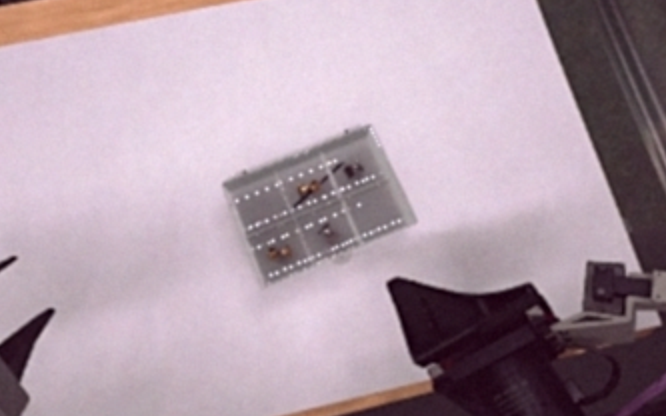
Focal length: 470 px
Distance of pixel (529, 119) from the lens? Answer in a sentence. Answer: From where the picture was taken, pixel (529, 119) is about 0.58 m away.
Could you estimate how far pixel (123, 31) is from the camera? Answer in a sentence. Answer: Pixel (123, 31) appears at a camera distance of 0.59 m.
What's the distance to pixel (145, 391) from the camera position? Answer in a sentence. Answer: In this image, the depth of pixel (145, 391) is roughly 0.50 m.
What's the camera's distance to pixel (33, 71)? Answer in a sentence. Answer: The camera depth at pixel (33, 71) is 0.57 m.
